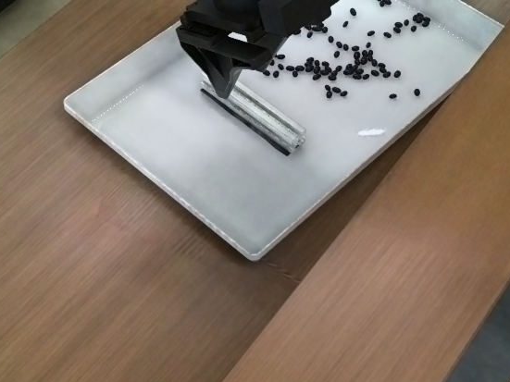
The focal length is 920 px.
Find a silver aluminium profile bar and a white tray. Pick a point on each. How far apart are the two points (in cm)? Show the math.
Silver aluminium profile bar: pixel (259, 123), depth ≈ 88.7 cm
White tray: pixel (194, 160), depth ≈ 87.2 cm
Offset in the image plane ≈ 7.1 cm
Depth offset = 88.7 − 87.2 = 1.5 cm
Straight-line distance = √(offset in the image plane² + depth offset²) = √(7.1² + 1.5²) = 7.3 cm
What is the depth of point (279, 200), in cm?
84.6
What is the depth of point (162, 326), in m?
0.772
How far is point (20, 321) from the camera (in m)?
0.773
